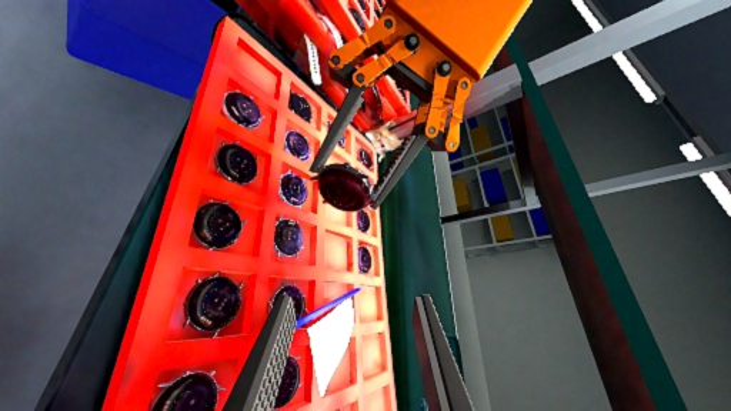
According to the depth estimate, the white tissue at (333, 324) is 29.3 centimeters from the camera.
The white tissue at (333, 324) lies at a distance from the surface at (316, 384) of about 5.9 centimeters.
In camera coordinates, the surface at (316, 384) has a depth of 26.0 centimeters.
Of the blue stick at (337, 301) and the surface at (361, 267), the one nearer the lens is the blue stick at (337, 301).
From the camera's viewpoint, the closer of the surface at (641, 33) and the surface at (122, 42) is the surface at (641, 33).
